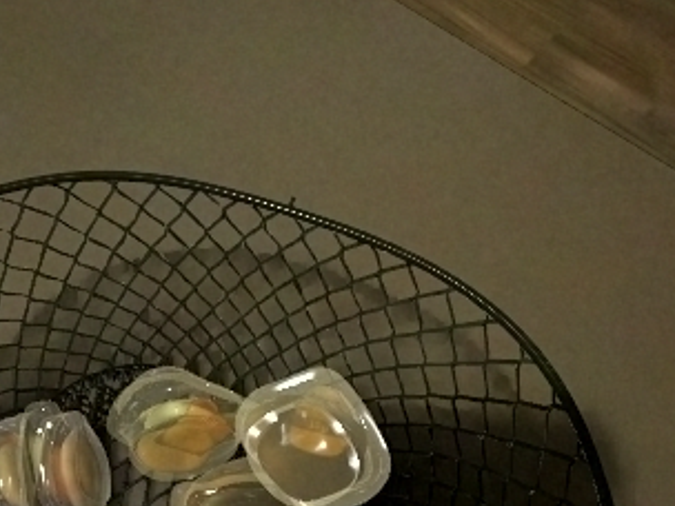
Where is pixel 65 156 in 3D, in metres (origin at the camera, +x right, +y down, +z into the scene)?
(-0.120, -0.043, 0.328)

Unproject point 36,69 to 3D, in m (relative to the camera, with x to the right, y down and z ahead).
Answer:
(-0.142, -0.086, 0.348)

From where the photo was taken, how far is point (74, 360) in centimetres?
28.7

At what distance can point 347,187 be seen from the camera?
336mm

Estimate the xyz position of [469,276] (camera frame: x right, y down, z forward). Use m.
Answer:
(0.052, 0.009, 0.323)

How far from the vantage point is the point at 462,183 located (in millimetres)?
344

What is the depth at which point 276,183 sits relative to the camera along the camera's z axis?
13.13 inches

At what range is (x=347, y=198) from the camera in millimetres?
334

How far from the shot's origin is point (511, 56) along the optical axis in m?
1.60

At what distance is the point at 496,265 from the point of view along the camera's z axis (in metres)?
0.33

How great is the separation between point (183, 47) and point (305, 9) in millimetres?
64

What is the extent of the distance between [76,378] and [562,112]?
0.24 m

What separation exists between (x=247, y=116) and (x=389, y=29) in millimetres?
87

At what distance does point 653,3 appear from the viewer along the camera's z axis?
1708 mm

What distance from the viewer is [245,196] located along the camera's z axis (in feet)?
0.70

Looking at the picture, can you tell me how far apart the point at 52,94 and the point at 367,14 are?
15.8 centimetres

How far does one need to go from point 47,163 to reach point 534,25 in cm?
148.5

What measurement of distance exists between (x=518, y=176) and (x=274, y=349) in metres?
0.13
